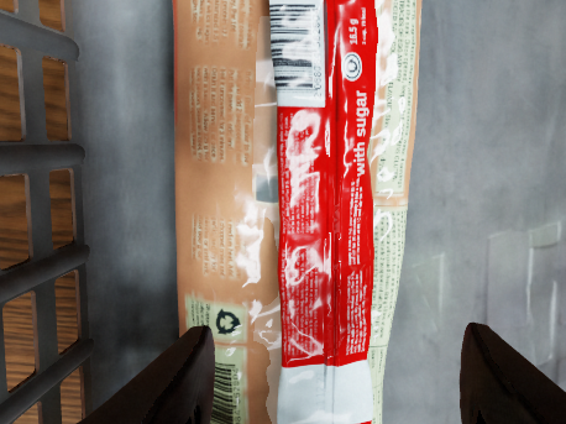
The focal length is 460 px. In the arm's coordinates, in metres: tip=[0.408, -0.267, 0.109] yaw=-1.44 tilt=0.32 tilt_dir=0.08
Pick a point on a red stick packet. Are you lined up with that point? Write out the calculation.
Red stick packet: pixel (331, 125)
Where the gripper would land: (325, 280)
Offset right in the image ≈ 0.002 m
Offset up in the image ≈ 0.048 m
Image right, in the arm's axes = (cos(yaw), sin(yaw)) = (cos(-1.44), sin(-1.44)) = (0.130, -0.991)
Image up, in the arm's axes = (-sin(yaw), cos(yaw)) = (0.991, 0.130)
Move = offset right · image right + offset up · image up = 0.002 · (0.130, -0.991) + 0.048 · (0.991, 0.130) = (0.048, 0.004) m
Goal = tip + move = (0.408, -0.267) + (0.048, 0.004) = (0.456, -0.263) m
Distance to move = √(0.048² + 0.004²) = 0.048 m
Lined up (within 0.02 m)? 0.048 ≥ 0.02, so no
